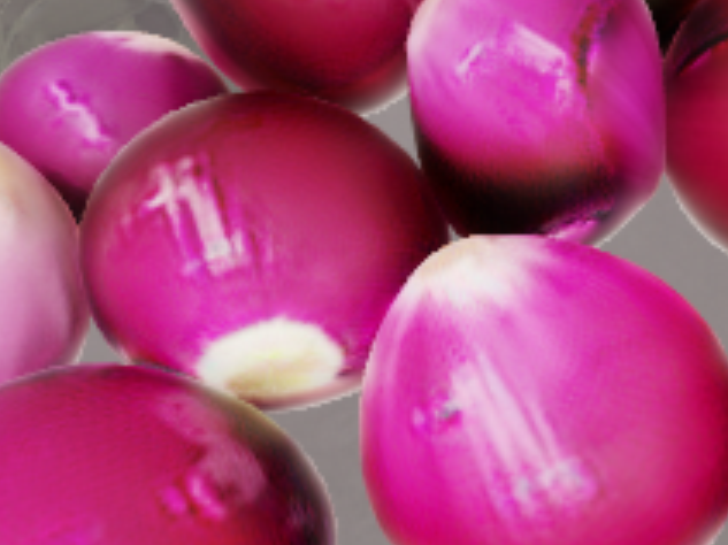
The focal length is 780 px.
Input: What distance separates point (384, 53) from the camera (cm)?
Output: The camera sees point (384, 53) at a depth of 20.4 cm.
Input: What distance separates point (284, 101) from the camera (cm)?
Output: The camera sees point (284, 101) at a depth of 19.2 cm.
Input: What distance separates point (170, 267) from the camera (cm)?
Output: The camera sees point (170, 267) at a depth of 17.4 cm.
